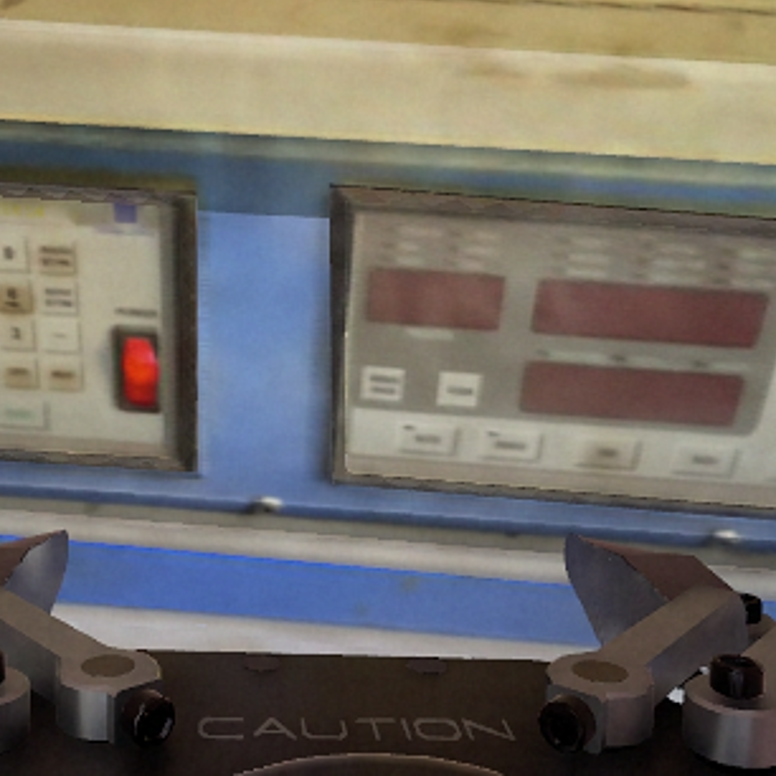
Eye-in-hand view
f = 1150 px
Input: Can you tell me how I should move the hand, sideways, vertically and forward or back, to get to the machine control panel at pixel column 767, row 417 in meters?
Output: I'd say 0.136 m right, 0.004 m up and 0.105 m forward.
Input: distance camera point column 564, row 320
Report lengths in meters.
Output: That's 0.327 m.
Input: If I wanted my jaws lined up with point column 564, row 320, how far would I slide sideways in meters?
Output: From here, 0.075 m right.
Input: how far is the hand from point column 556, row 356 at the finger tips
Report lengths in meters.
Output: Around 0.129 m to point column 556, row 356.
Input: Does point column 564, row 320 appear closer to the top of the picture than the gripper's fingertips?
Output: Yes.
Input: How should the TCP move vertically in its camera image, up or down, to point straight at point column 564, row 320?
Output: Move the hand up.
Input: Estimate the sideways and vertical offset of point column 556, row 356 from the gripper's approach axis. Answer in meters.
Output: The in-plane displacement from the gripper axis to point column 556, row 356 amounts to 0.074 m right and 0.022 m up.
